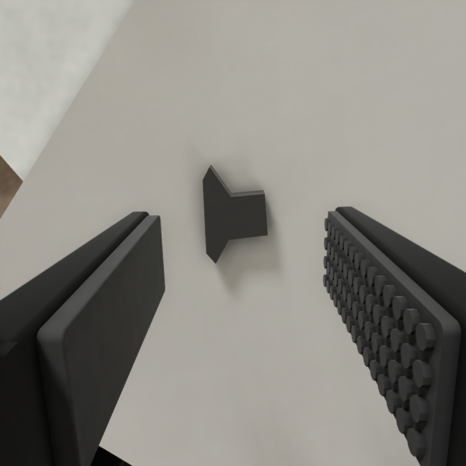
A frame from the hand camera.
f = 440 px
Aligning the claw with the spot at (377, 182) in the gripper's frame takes 5.0 centimeters right and 1.0 centimeters up.
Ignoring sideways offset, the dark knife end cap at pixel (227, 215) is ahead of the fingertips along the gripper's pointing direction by 4.3 centimeters.
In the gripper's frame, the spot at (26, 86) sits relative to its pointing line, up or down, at 4.5 centimeters up.
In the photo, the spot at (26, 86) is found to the left of the gripper.
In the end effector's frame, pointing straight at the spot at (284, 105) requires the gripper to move up.
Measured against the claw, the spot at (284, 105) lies right.
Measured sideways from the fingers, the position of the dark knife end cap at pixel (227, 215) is 0.5 centimeters left.
